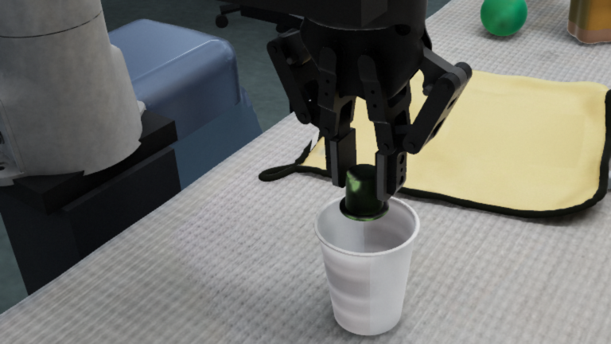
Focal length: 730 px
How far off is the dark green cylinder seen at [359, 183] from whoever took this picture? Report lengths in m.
about 0.476 m
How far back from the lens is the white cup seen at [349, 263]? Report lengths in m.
about 0.487 m
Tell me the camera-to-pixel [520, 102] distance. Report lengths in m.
about 0.817 m
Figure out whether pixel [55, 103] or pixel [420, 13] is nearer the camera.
pixel [420, 13]
